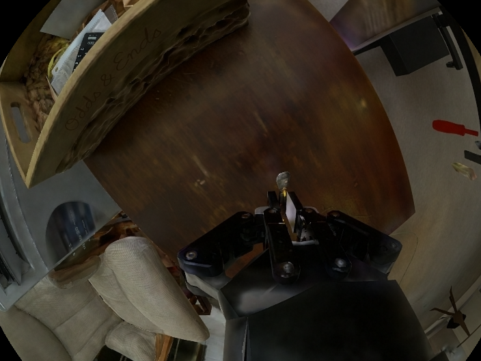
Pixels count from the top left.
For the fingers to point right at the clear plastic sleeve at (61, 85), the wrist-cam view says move up.
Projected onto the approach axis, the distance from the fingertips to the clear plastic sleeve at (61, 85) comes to 10 mm.
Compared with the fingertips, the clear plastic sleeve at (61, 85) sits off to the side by 266 mm left.
